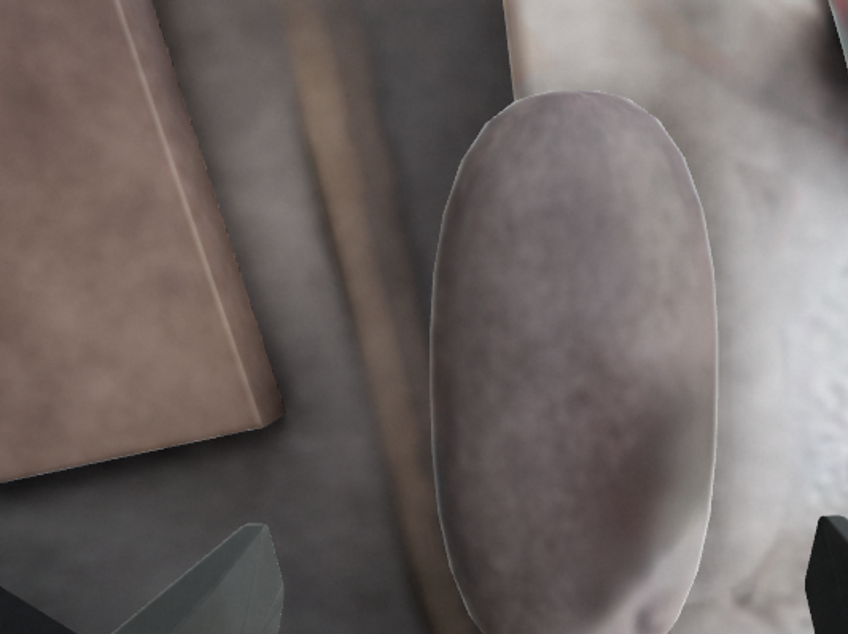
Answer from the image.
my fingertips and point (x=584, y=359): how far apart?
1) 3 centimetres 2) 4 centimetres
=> 2) 4 centimetres
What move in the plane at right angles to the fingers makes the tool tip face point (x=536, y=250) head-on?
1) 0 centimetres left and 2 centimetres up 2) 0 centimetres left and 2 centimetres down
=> 1) 0 centimetres left and 2 centimetres up
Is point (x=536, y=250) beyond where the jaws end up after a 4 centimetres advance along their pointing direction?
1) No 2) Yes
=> 2) Yes
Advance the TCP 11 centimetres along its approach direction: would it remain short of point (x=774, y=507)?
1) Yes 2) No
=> 2) No
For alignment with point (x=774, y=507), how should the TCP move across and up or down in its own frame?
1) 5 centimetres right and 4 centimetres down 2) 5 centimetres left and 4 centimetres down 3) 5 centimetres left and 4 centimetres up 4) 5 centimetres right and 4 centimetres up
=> 1) 5 centimetres right and 4 centimetres down
